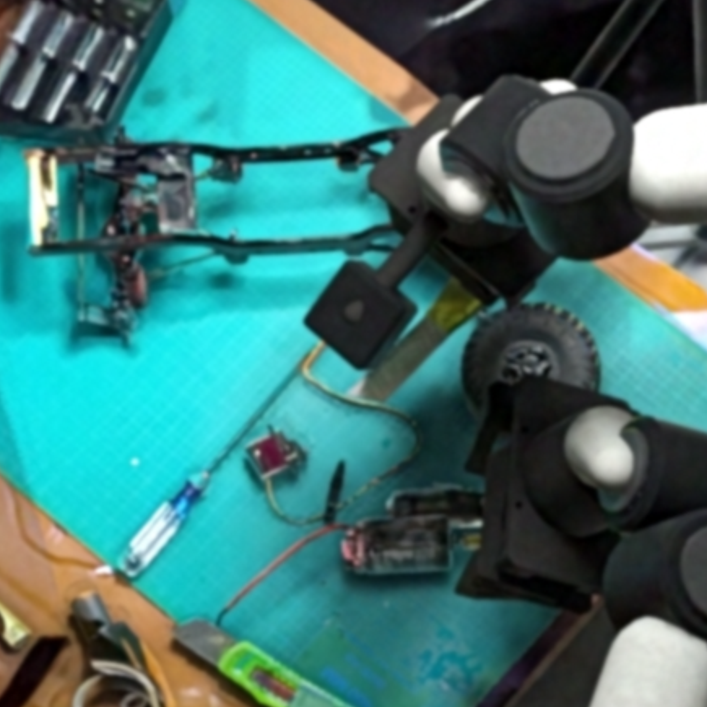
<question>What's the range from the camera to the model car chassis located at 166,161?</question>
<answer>Looks like 2.40 m.</answer>
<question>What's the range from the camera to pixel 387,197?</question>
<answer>Looks like 2.22 m.</answer>
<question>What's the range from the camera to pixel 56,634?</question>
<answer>Looks like 2.36 m.</answer>
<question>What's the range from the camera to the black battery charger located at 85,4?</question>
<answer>Looks like 2.48 m.</answer>
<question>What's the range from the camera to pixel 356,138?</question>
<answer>Looks like 2.40 m.</answer>
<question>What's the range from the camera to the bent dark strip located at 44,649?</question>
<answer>Looks like 2.36 m.</answer>
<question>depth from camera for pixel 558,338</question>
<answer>Its depth is about 2.38 m.</answer>
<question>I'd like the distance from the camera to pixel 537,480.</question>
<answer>It's 2.19 m away.</answer>
